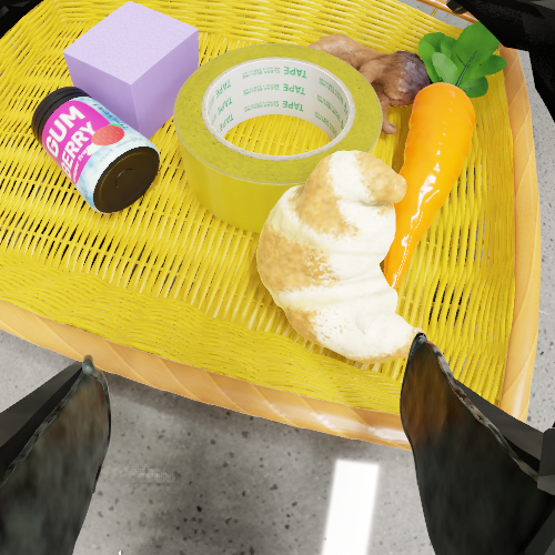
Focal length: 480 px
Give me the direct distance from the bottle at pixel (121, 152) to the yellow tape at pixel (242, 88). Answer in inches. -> 3.4
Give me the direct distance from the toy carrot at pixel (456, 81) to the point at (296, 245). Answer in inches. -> 6.9
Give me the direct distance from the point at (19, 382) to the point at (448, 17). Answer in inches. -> 17.0
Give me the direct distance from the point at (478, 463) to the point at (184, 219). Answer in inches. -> 8.3
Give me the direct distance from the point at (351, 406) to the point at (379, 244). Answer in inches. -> 2.6
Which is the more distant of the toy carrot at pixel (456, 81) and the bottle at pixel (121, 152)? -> toy carrot
